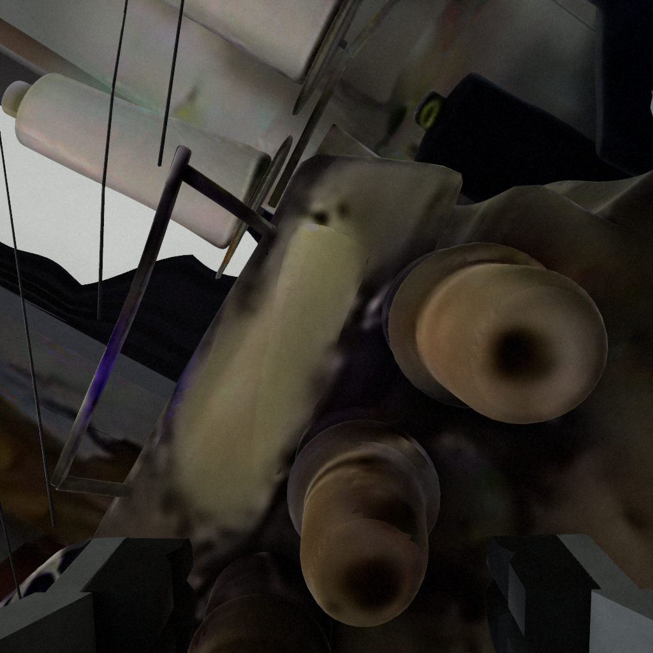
Please say if the spot at pixel (551, 508) is on the left or right of the tool.
right
Am I to the right of the thread at (116, 68), meaning I should slide left? Reply YES or NO.
YES
need to line the fingers up with the thread stand at (308, 130), which way, left or right?
left
